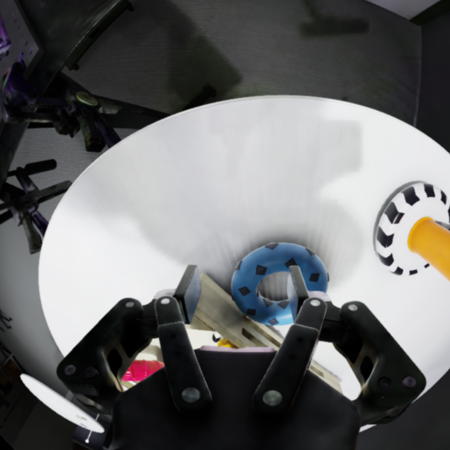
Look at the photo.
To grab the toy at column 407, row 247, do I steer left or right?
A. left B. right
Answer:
B
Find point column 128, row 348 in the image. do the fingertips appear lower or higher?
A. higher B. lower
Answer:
A
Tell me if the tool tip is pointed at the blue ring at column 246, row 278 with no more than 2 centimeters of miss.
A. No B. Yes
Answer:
A
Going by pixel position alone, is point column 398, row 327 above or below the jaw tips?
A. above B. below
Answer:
B
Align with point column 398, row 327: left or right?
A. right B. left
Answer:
A
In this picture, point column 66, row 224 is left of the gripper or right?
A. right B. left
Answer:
B
